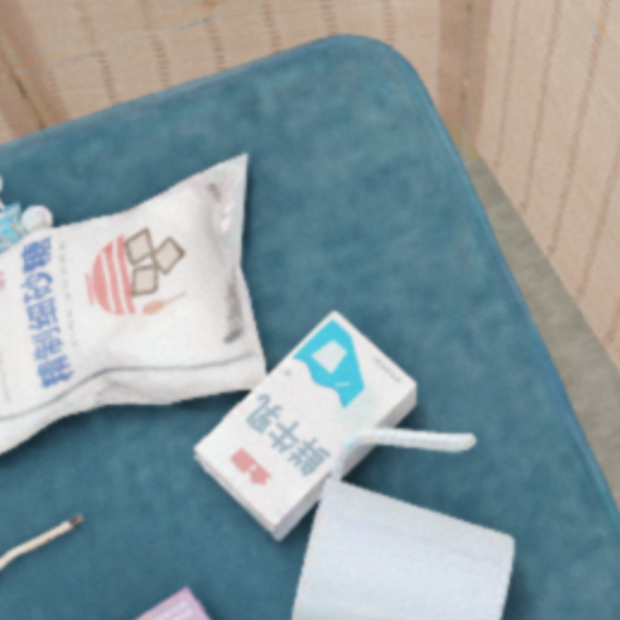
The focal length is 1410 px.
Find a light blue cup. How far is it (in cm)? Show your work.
Location: (434, 568)
Edges: (314, 520), (514, 552)
Size in pixels = sqrt((514 - 314)^2 + (552 - 520)^2) = 203 px
Physical size ≈ 10.5 cm
Depth = focal length * physical size / size in pixels = 1410 * 10.5 / 203 = 72.9 cm
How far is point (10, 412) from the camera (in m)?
0.78
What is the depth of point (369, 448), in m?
0.80
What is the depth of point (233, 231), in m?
0.84
